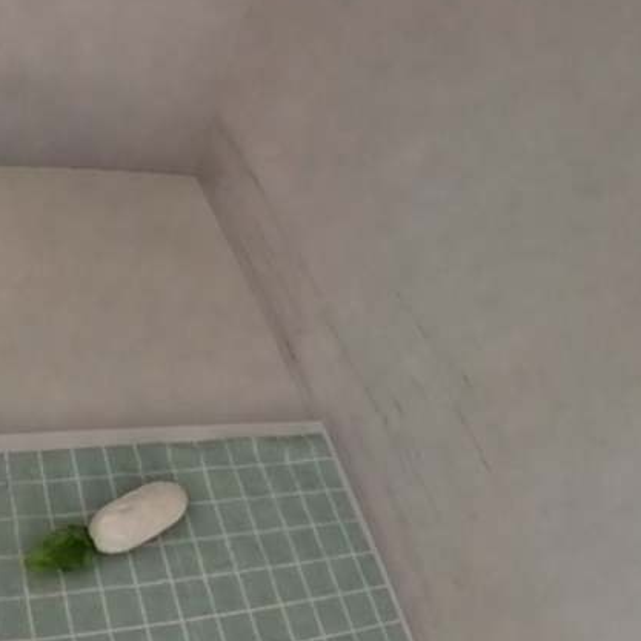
What's the range from the camera to the white radish at column 106, row 531, in inches? Roughly is fine.
Depth: 26 in.
Is point column 260, row 91 more in the foreground than point column 571, row 243? (Y/N)
N.
Depth to point column 262, row 591, please. (Unit: inches) Roughly is fine.
28 in from the camera.
How far into the scene is point column 263, row 561, counting from the camera, in inches? Roughly is fine.
It's 29 in away.
Determine the distance from point column 172, row 240 to the white radish at column 106, row 531. (Unit: inches) Roughly is fine.
I'd say 26 in.
Depth estimate for point column 60, row 383, please. (Unit: inches) Roughly is fine.
34 in from the camera.
What's the depth of point column 504, row 86 in this frame, in inches? Roughly is fine.
27 in from the camera.
